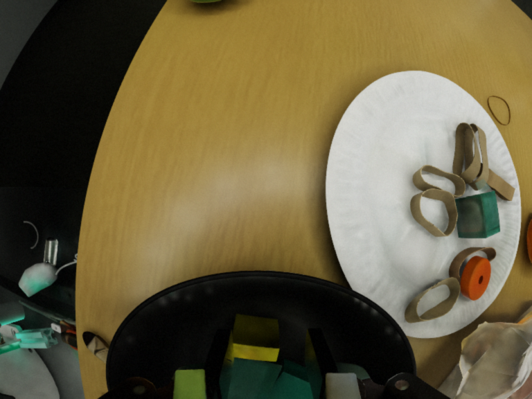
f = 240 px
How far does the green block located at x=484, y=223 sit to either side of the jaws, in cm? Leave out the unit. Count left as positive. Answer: -16.3
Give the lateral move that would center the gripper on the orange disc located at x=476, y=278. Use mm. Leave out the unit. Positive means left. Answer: -167
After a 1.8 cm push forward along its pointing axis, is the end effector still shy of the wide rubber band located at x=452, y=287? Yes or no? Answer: yes
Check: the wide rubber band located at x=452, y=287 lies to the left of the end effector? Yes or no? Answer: no
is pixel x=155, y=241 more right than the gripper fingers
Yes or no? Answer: no
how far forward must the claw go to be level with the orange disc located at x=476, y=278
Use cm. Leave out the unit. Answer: 2.7
